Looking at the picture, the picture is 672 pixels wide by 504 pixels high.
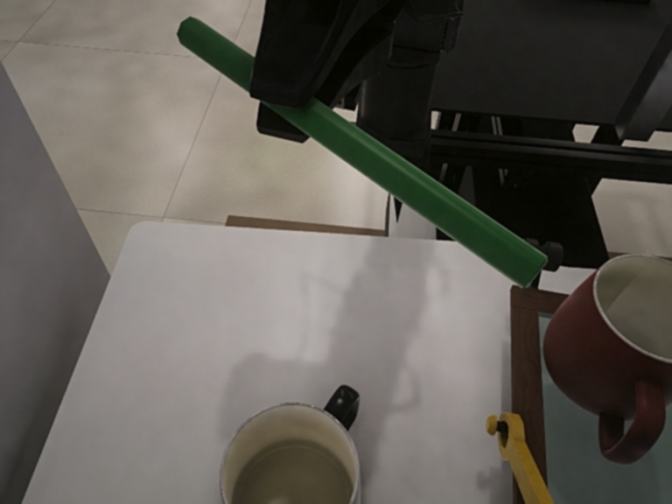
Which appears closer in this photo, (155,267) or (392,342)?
(392,342)

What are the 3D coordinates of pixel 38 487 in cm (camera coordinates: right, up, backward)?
(-21.6, -17.1, -38.2)

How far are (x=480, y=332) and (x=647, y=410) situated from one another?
0.606 ft

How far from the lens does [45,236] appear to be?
0.486 m

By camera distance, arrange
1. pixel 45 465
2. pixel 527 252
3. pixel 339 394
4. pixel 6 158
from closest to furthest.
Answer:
pixel 527 252 < pixel 339 394 < pixel 45 465 < pixel 6 158

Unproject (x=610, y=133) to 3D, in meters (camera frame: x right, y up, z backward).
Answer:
(0.522, 0.226, -1.002)

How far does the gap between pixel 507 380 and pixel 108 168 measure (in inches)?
57.38

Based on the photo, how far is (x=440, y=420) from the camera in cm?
42.4

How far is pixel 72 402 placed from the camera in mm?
422

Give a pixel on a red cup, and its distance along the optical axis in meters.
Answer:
(630, 337), 0.400 meters

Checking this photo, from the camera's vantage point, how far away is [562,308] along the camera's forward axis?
365 millimetres

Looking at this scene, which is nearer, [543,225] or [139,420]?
[139,420]

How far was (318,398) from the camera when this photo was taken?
0.432 metres

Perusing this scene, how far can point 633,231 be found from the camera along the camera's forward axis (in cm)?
150.9

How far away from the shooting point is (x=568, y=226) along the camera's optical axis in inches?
38.13

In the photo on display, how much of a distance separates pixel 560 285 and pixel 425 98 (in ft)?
0.747

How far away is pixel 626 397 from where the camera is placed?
32.8 centimetres

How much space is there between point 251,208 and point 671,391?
128.7 centimetres

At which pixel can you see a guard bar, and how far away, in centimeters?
[470, 227], 17.0 centimeters
